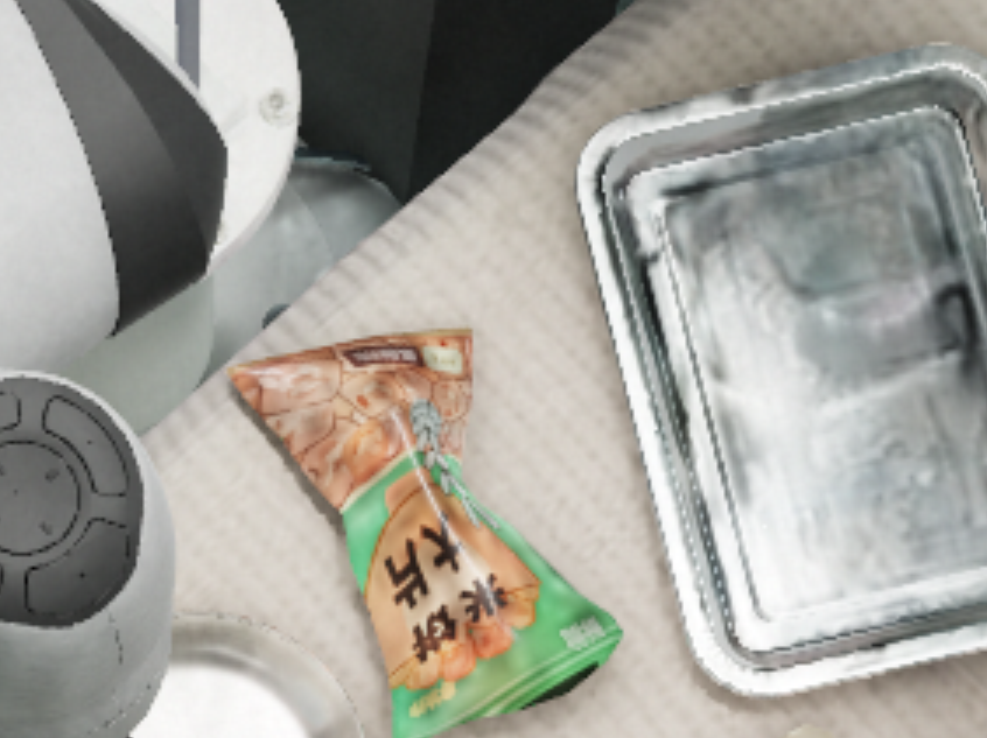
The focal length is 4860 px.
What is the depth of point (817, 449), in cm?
200.7
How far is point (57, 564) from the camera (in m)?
1.350
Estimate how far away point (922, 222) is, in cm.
202.0
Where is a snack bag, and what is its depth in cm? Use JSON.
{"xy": [526, 641], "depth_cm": 196.3}
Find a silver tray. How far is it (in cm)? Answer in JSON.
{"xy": [824, 232], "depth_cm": 202.0}
